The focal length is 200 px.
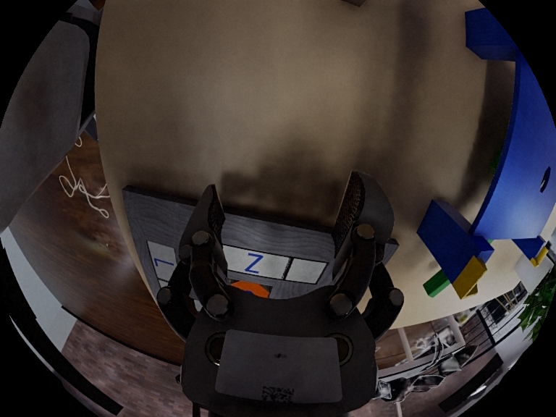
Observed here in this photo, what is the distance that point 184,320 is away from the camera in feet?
0.216

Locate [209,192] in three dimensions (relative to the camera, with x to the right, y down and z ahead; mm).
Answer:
(-40, -9, 112)

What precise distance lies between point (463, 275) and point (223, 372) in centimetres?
14.8

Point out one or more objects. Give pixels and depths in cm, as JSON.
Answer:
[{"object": "blue stand", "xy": [473, 250], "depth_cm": 8.2}]

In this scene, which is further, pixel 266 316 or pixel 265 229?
pixel 265 229

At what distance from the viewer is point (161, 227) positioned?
0.140 m

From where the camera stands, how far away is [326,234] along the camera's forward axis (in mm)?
139

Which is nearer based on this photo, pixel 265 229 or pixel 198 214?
pixel 198 214

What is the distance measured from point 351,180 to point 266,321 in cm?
7.5

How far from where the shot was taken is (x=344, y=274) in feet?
0.233

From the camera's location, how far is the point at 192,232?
9.6cm

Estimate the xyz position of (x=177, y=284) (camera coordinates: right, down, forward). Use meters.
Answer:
(-0.048, 0.036, 0.082)

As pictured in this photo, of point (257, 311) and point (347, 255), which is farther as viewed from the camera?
point (347, 255)

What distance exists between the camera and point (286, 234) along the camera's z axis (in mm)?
140

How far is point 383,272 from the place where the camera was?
3.31 inches

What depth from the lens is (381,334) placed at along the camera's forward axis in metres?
0.061

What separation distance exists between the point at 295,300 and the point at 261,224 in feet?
0.243

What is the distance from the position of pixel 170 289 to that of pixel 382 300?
94 mm
